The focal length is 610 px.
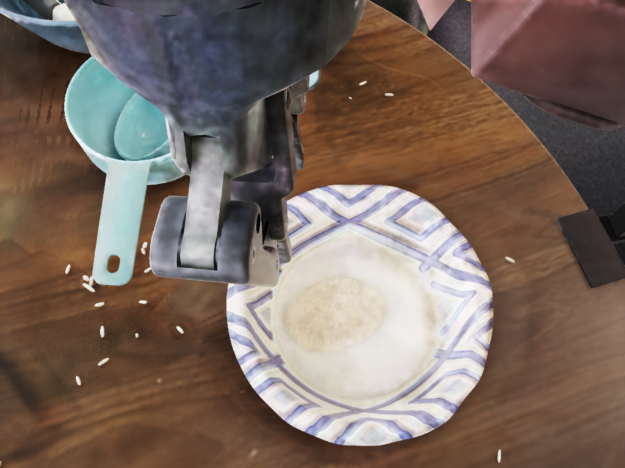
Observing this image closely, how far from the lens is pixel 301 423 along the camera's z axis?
30.9 cm

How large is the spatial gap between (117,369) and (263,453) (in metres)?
0.10

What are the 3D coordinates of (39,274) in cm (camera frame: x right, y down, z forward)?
(-16.8, 2.5, 37.4)

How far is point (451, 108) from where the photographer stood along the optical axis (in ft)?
1.43

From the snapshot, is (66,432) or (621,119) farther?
(66,432)

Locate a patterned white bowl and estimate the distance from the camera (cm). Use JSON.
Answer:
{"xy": [421, 260], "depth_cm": 37.2}

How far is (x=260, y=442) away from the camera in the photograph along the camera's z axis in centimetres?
33.8

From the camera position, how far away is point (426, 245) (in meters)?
0.37

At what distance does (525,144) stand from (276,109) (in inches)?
11.66

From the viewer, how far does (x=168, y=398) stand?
346mm

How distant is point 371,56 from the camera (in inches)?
17.76

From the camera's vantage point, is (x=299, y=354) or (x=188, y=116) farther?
(x=299, y=354)

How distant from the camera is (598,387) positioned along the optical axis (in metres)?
0.36

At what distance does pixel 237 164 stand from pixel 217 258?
2.6cm

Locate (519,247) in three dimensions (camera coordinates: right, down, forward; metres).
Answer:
(0.133, 0.008, 0.392)

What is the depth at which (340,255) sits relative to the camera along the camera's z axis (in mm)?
384

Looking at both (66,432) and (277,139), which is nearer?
(277,139)

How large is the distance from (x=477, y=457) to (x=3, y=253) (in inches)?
12.15
